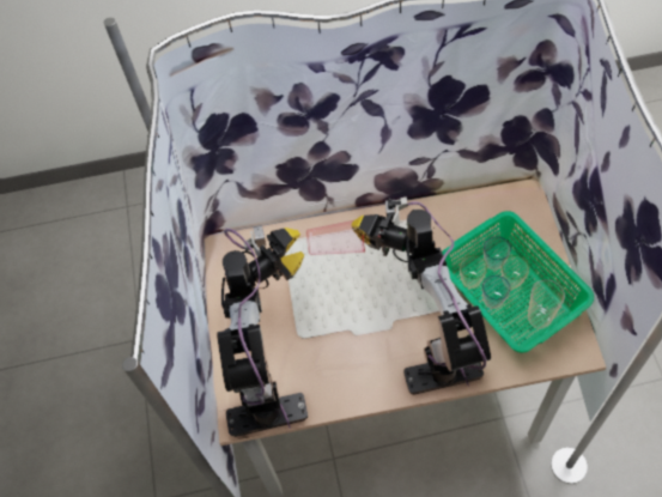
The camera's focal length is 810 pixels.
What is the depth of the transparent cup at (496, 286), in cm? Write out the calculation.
Actual size ~ 8.9 cm
Opposite edges: (496, 275), (496, 308)
Apparent size = 308 - 275 = 33 px
Distance from the camera = focal length * actual size / apparent size = 810 * 8.9 / 33 = 218.5 cm
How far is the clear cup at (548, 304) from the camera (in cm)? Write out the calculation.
Actual size ~ 7.8 cm
Opposite edges: (529, 301), (560, 306)
Apparent size = sqrt((560 - 529)**2 + (306 - 301)**2) = 31 px
Distance from the camera = focal length * actual size / apparent size = 810 * 7.8 / 31 = 203.8 cm
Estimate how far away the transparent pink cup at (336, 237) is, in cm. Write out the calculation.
Actual size ~ 14.1 cm
Opposite edges: (306, 240), (363, 236)
Apparent size = sqrt((363 - 306)**2 + (240 - 236)**2) = 57 px
Distance from the camera = focal length * actual size / apparent size = 810 * 14.1 / 57 = 200.4 cm
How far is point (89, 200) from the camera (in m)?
3.295
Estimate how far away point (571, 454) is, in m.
2.631
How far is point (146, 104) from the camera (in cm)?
193.3
